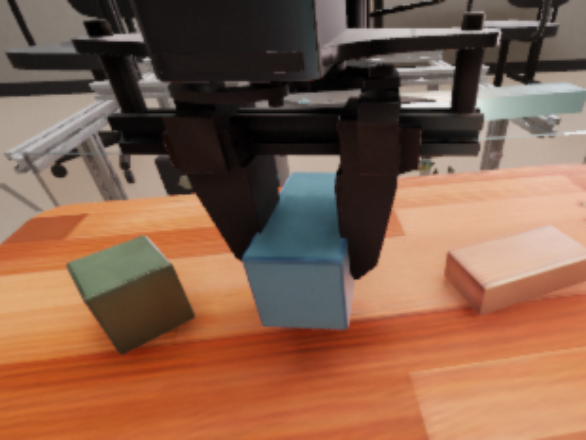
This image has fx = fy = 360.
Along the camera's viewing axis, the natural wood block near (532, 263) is 134 mm out.
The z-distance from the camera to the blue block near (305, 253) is 102 mm.
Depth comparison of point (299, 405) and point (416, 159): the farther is point (299, 405).
